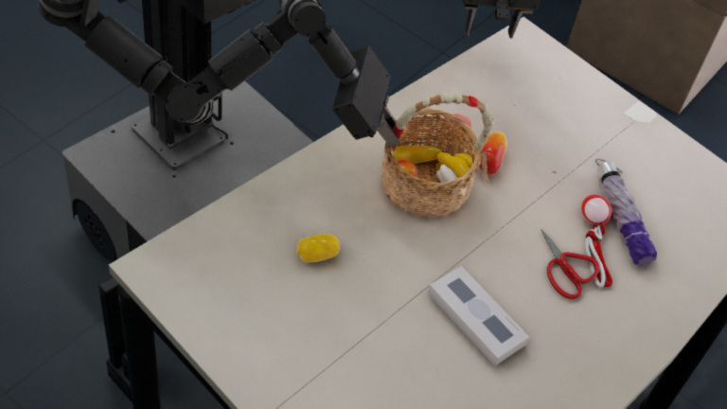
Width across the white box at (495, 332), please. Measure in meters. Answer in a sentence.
It's about 0.08 metres across.
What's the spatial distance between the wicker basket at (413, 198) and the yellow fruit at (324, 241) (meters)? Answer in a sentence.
It's about 0.20 metres.
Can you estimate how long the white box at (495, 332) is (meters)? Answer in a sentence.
I'd guess 0.19 metres.
